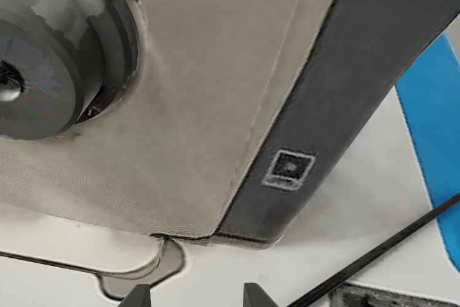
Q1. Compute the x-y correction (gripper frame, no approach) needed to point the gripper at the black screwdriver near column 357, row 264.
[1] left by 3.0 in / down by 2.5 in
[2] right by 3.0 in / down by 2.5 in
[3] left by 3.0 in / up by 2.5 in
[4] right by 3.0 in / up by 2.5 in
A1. 2

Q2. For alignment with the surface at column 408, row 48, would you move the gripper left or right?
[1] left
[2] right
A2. 2

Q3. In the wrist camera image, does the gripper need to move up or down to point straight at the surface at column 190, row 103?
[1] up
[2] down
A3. 1

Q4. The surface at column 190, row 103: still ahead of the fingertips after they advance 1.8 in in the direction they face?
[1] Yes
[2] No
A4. 1

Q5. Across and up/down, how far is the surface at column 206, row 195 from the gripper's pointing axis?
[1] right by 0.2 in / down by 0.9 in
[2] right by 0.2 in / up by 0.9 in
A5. 1

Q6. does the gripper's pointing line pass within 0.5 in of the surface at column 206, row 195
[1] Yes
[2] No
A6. 2

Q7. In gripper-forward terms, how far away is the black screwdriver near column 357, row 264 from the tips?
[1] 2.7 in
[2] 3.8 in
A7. 2

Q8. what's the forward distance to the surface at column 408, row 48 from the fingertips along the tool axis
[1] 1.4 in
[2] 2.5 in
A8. 2

